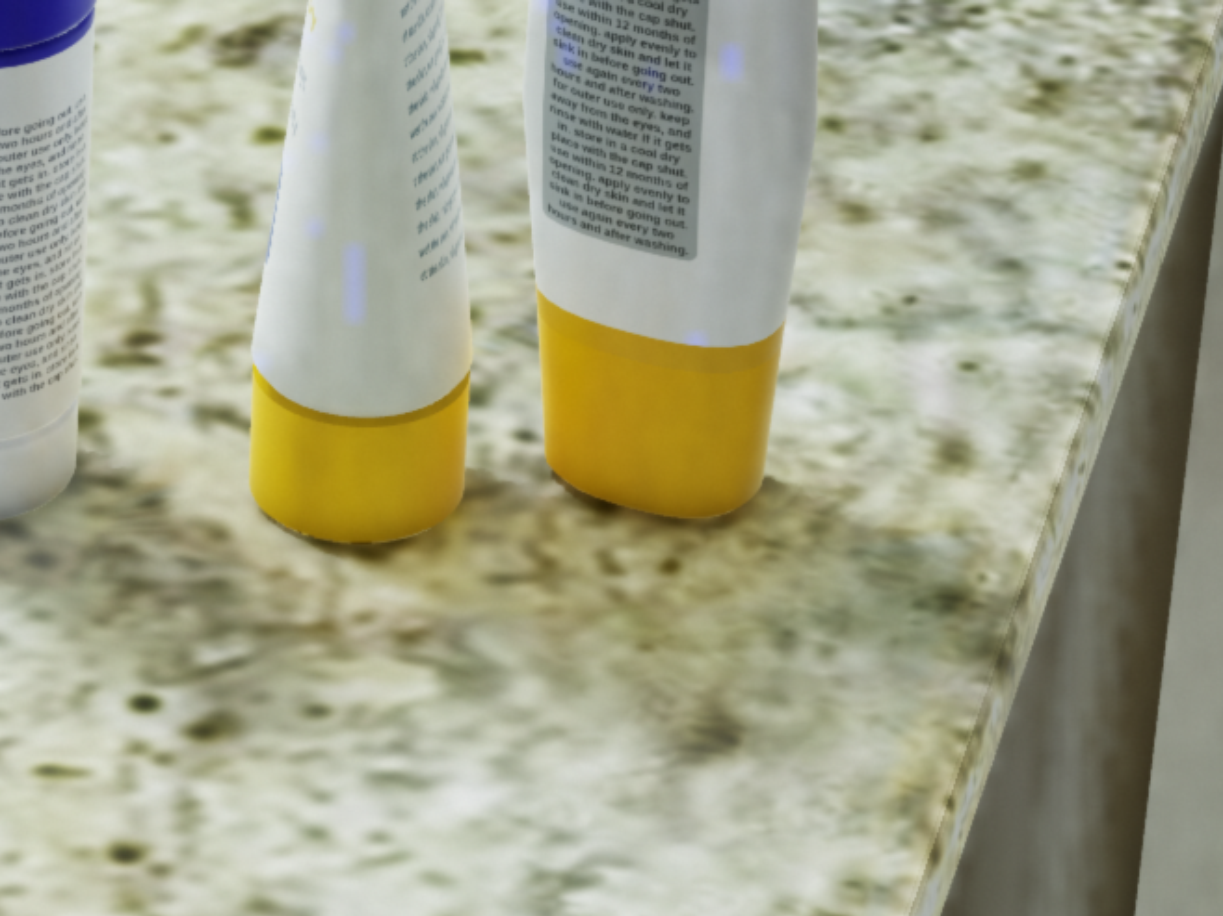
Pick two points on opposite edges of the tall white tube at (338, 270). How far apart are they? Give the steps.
Real size ≈ 3.0 cm
Opposite edges: (263, 269), (466, 273)
Size in the image = √((466 − 263)² + (273 − 269)²) = 203 px
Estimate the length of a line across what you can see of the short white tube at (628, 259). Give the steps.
Real size ≈ 4.0 cm
Opposite edges: (533, 259), (795, 259)
Size in the image = 795 − 533 = 262 px
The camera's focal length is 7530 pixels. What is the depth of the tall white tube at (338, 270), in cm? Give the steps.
Depth = focal length × real size ÷ size in the image = 7530 × 3.0 ÷ 203 = 111.3 cm
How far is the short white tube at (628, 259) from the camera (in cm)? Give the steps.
Depth = focal length × real size ÷ size in the image = 7530 × 4.0 ÷ 262 = 115.0 cm
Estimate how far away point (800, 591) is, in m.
1.133
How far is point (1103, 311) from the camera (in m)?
1.200
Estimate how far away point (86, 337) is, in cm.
118.8
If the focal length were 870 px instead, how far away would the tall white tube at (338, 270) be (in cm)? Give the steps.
Depth = focal length × real size ÷ size in the image = 870 × 3.0 ÷ 203 = 12.9 cm
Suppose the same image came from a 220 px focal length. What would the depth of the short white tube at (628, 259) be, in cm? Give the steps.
Depth = focal length × real size ÷ size in the image = 220 × 4.0 ÷ 262 = 3.4 cm
